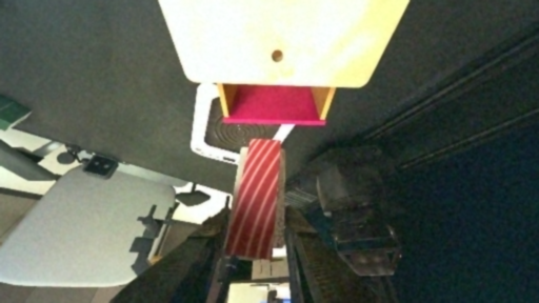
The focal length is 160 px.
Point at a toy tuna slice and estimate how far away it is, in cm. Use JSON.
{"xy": [246, 228], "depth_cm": 9.2}
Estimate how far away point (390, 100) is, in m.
0.27
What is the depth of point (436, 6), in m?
0.18
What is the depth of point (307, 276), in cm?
6.8
